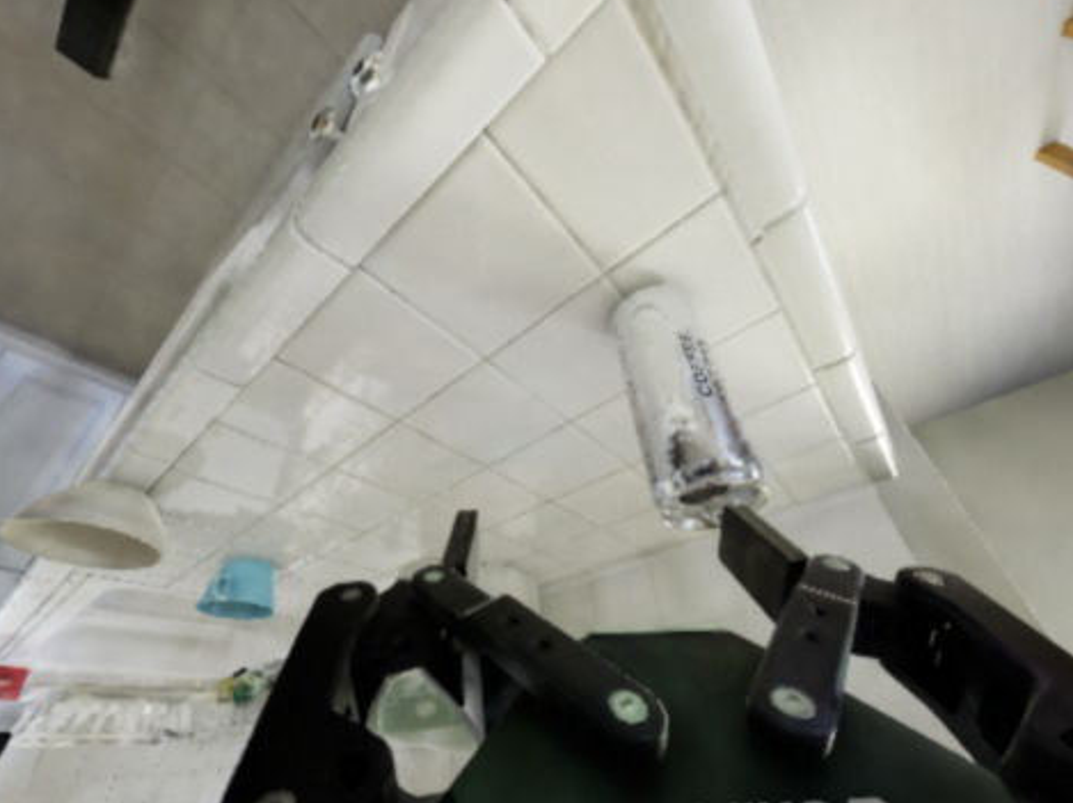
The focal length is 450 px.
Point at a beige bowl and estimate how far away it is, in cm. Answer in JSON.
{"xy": [85, 536], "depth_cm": 48.7}
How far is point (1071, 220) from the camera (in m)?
1.28
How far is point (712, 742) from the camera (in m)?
0.07
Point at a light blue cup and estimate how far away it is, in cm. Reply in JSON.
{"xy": [245, 584], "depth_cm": 61.4}
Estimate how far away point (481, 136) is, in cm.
22.8
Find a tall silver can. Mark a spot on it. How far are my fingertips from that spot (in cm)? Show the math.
Where the fingertips would meet: pixel (597, 518), depth ≈ 17.0 cm
Tall silver can: pixel (680, 438), depth ≈ 23.0 cm
Ahead = object depth - fingertip depth = 23.0 - 17.0 = 6.0 cm
Right of the fingertips ≈ 5.3 cm
Down from the fingertips ≈ -3.0 cm
Straight-line distance = √(ahead² + right² + down²) = √(6.0² + 5.3² + (-3.0)²) = 8.5 cm
